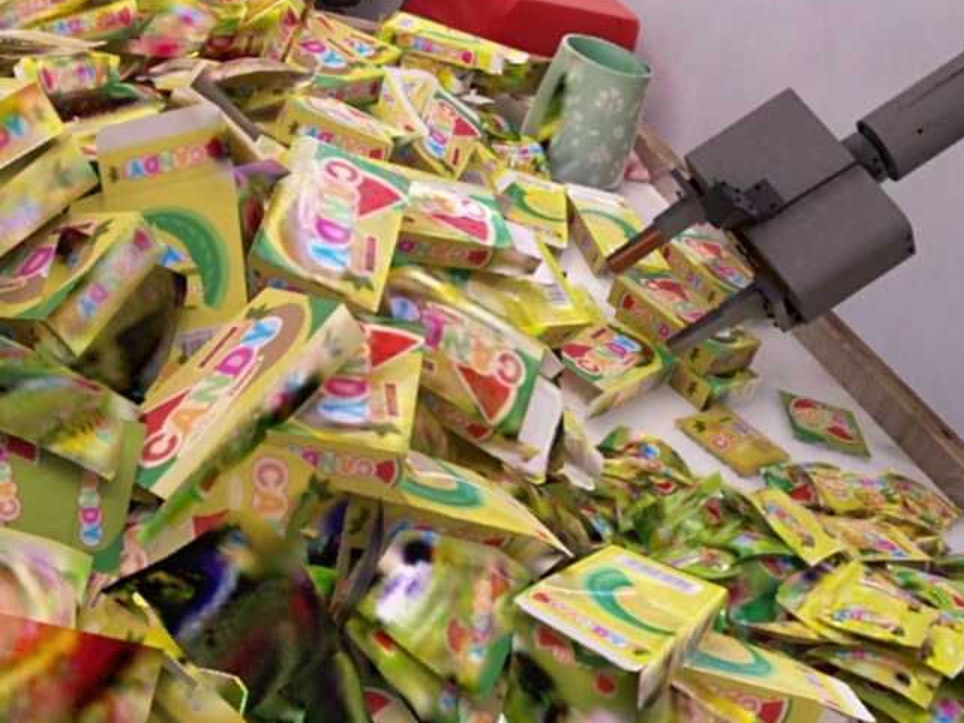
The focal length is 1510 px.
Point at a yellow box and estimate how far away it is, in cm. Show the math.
Position in the image: (477, 59)
Edges: (380, 25), (503, 64)
Apparent size = sqrt((503 - 380)**2 + (64 - 25)**2) = 129 px
Actual size ~ 10.7 cm
Distance from the camera = focal length * actual size / apparent size = 1510 * 10.7 / 129 = 125.2 cm
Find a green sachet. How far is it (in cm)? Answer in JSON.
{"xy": [816, 426], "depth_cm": 101.2}
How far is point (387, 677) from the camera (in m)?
0.536
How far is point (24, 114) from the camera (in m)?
0.549
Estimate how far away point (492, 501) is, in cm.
61.3
